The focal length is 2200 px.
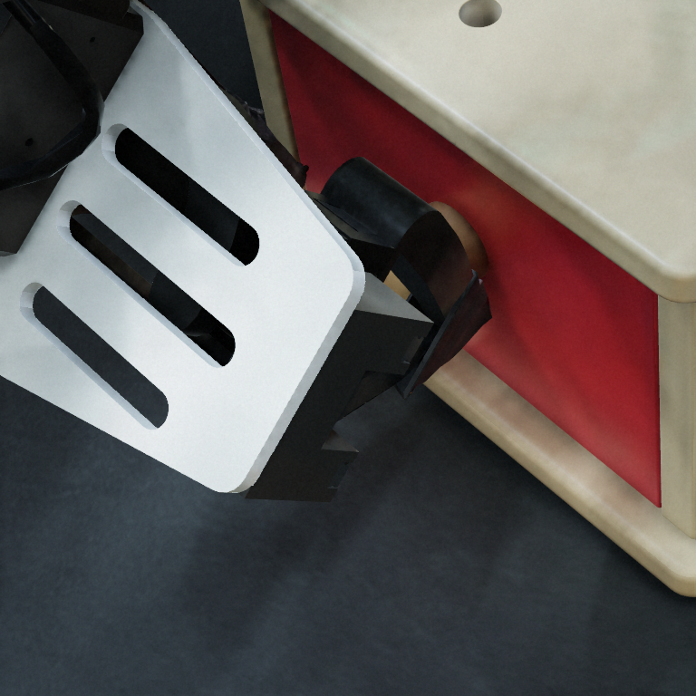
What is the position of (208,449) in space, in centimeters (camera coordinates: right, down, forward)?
(-2.1, 1.6, 33.9)

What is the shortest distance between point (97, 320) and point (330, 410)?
42 millimetres

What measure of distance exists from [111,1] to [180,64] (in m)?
0.015

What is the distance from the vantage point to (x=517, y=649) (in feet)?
1.544

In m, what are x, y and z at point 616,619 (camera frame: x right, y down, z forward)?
(0.058, 0.058, 0.472)

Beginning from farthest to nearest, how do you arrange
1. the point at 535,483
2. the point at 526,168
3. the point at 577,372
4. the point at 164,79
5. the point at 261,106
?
1. the point at 261,106
2. the point at 535,483
3. the point at 577,372
4. the point at 526,168
5. the point at 164,79

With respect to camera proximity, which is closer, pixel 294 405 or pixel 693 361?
pixel 294 405

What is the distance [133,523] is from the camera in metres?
0.503

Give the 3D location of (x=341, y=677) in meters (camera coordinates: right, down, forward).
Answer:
(-0.001, 0.071, 0.472)

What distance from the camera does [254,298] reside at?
33.6 cm

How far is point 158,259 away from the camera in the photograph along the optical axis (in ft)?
1.141

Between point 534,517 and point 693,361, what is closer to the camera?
point 693,361

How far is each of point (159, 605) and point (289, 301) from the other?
17.2cm

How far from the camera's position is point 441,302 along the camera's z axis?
1.337 feet

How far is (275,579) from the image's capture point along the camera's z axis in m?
0.489

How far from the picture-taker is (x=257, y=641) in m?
0.480

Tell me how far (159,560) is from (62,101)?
0.170 m

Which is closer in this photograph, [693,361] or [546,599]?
[693,361]

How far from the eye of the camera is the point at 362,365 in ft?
1.113

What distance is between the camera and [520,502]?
0.493 meters

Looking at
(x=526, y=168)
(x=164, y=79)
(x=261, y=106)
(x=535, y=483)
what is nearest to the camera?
(x=164, y=79)

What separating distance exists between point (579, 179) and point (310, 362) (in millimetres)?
94

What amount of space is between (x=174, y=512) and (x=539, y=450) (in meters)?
0.085
